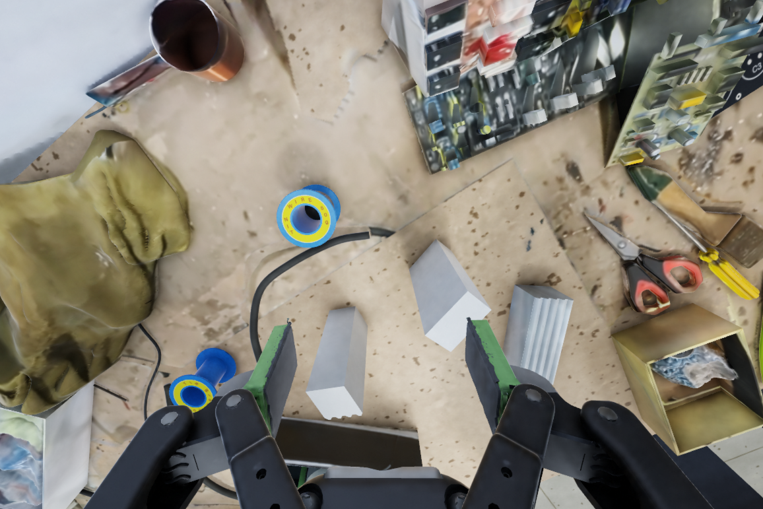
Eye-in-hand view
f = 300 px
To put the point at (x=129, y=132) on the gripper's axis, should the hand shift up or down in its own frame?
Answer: up
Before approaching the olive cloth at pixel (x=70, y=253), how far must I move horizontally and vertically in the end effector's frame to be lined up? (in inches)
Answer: 11.0 inches left, then 0.7 inches down
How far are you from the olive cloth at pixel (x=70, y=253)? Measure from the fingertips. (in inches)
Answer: 11.9 inches
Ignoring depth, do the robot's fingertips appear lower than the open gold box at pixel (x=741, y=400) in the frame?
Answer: no
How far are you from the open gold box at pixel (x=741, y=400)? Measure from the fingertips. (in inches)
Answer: 16.4 inches
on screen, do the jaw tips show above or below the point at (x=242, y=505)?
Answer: above
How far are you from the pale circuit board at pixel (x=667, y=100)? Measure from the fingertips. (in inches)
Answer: 10.2 inches
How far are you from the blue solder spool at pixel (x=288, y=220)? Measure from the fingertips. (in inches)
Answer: 5.3 inches
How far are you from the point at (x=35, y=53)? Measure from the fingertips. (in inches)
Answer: 11.3 inches
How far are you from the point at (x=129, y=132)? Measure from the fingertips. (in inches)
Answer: 11.8 inches
